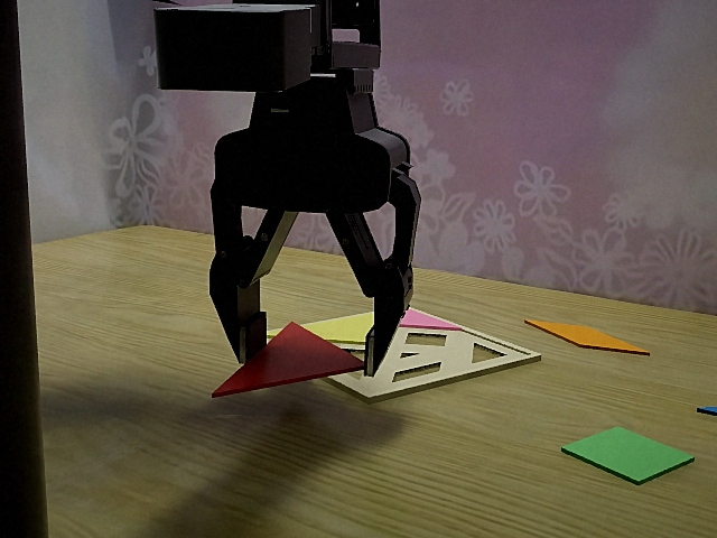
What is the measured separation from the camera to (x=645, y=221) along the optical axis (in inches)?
26.33

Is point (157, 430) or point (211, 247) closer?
point (157, 430)

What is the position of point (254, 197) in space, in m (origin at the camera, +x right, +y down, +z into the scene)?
(-0.049, -0.034, 0.424)

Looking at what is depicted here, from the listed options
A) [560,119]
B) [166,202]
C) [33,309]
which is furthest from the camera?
[166,202]

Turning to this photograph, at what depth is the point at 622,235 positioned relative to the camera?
0.68 metres

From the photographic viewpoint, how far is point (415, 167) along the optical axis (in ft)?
2.54

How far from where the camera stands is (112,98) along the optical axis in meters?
0.89

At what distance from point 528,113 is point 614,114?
0.220 ft

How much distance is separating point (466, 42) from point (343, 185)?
1.194ft

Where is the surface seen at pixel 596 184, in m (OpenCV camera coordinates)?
(0.183, -0.065, 0.692)

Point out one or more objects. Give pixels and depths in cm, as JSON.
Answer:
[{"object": "large red triangle", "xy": [280, 364], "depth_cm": 45.2}, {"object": "orange parallelogram", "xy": [566, 332], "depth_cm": 60.0}, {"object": "tangram board", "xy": [459, 350], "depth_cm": 55.7}, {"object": "pink small triangle", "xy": [407, 322], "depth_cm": 60.6}, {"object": "green square", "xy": [642, 465], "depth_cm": 40.2}]

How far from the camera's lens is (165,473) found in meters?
0.39

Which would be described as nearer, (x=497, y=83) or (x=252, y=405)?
(x=252, y=405)

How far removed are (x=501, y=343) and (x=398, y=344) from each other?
65 millimetres

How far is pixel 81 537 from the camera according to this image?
0.34 m

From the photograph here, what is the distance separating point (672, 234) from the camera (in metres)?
0.66

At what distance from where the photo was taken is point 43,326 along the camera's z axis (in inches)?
23.42

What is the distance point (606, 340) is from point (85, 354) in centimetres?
32.8
